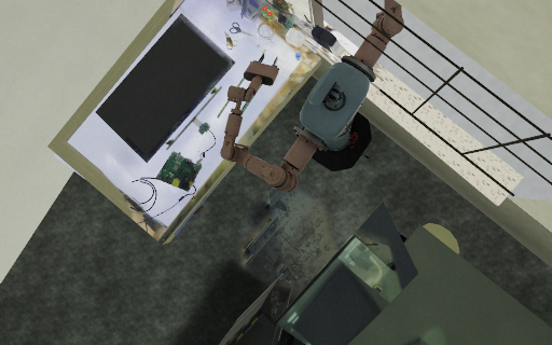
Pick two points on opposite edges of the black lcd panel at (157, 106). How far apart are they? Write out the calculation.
Physical size: about 71.2 cm
Opposite edges: (126, 143), (214, 43)
Size in pixels = sqrt((214 - 126)^2 + (143 - 43)^2) = 133 px
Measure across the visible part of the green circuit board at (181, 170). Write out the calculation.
Physical size: about 18.5 cm
Opposite edges: (164, 163), (195, 177)
Size in pixels = sqrt((195 - 164)^2 + (177 - 163)^2) = 34 px
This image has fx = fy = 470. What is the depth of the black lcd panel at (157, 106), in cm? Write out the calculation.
Distance = focal length * physical size / size in pixels = 470 * 71.2 / 133 = 251.6 cm
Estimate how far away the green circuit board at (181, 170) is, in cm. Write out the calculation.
Distance = focal length * physical size / size in pixels = 470 * 18.5 / 34 = 255.7 cm
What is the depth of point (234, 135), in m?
2.13
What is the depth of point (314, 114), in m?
1.85
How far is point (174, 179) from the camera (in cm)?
244.7
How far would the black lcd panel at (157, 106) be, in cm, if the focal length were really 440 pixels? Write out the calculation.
Distance = focal length * physical size / size in pixels = 440 * 71.2 / 133 = 235.5 cm
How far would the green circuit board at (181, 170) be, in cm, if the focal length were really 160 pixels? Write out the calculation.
Distance = focal length * physical size / size in pixels = 160 * 18.5 / 34 = 87.1 cm
